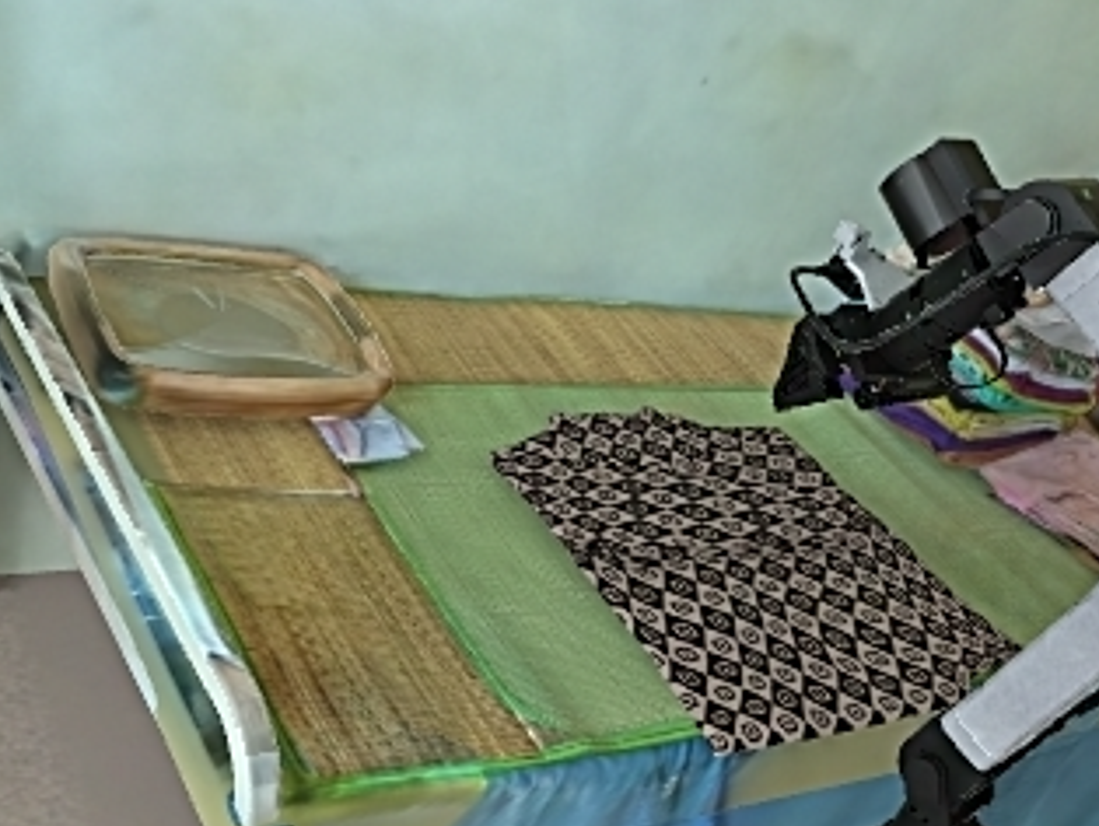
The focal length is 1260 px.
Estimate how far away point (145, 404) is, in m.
1.301
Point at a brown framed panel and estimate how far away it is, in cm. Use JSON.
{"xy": [208, 320], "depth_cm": 140.8}
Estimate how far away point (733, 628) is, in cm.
132.1
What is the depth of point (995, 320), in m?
0.908
